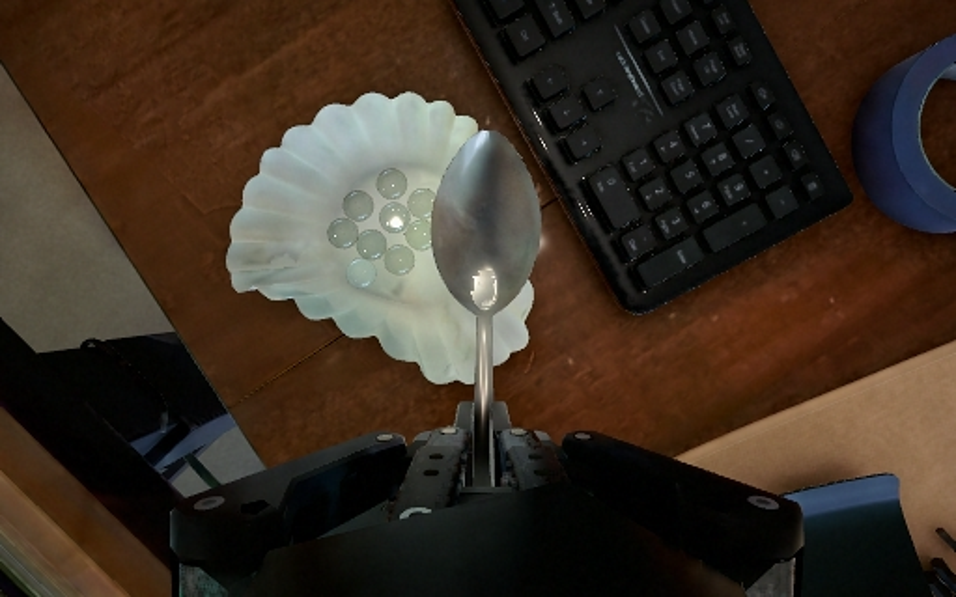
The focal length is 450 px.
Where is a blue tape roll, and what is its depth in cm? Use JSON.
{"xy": [887, 170], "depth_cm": 25.5}
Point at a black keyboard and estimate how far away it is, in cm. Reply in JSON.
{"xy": [686, 168], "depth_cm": 25.1}
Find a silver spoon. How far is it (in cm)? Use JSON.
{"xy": [492, 219], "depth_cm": 17.9}
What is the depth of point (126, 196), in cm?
27.1
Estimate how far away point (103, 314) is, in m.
1.02
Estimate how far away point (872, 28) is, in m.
0.27
